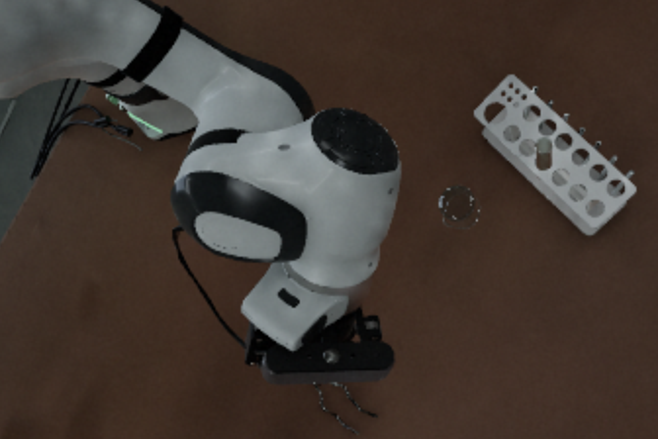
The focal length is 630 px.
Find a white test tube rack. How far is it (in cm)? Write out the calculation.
Position in the image: (588, 198)
Opposite edges: (493, 92), (618, 211)
Apparent span = √((618 - 493)² + (211 - 92)²) = 173 px
Real span ≈ 21.9 cm
Distance from the camera = focal length × real span / apparent span = 630 × 21.9 / 173 = 79.8 cm
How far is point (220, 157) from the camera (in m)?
0.479
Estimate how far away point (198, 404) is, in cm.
106.5
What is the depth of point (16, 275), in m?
1.179
